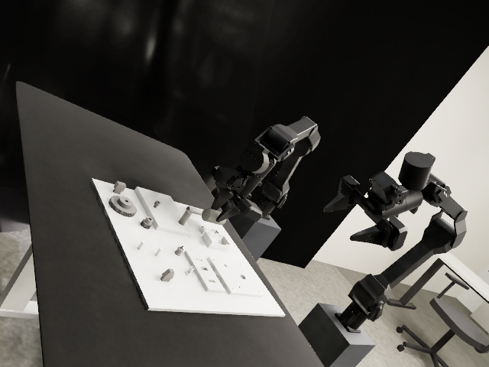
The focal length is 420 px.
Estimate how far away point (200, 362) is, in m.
0.69
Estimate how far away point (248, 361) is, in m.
0.76
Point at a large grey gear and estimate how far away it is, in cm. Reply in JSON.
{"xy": [121, 206], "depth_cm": 91.2}
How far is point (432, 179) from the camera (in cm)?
90.2
